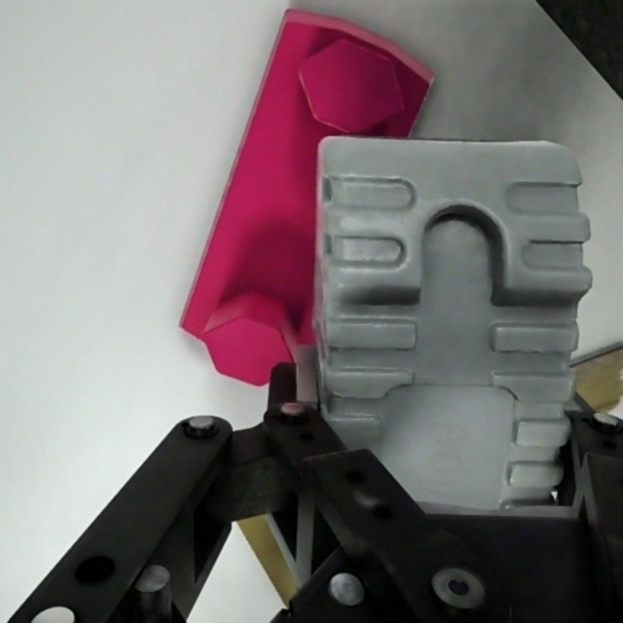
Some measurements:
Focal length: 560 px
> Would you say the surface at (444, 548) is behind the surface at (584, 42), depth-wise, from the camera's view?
nope
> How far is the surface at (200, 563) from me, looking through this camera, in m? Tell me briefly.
Close to 0.106 m.
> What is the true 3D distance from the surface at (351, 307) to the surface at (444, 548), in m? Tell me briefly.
Best guess: 0.055 m.
